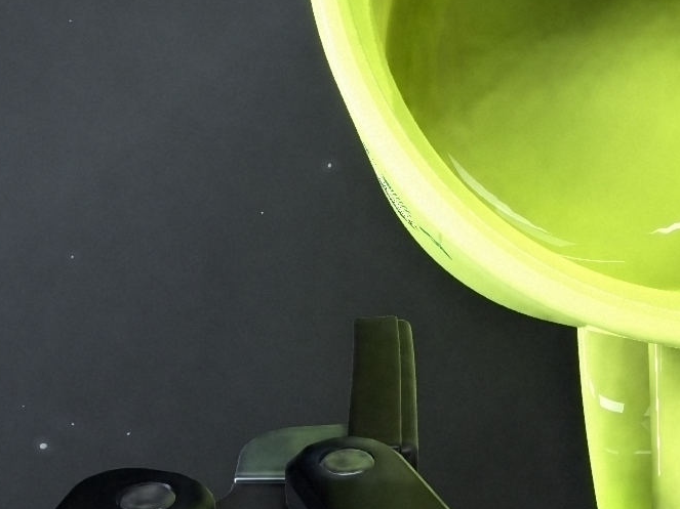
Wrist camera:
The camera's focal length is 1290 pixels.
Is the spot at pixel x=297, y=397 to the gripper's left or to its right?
Left for the spot at pixel x=297, y=397.

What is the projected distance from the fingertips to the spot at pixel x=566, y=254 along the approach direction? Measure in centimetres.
Around 4.3cm forward.

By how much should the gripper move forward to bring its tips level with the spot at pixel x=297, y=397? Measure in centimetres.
4.4cm in the pointing direction.

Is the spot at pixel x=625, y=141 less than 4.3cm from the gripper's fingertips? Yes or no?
No.

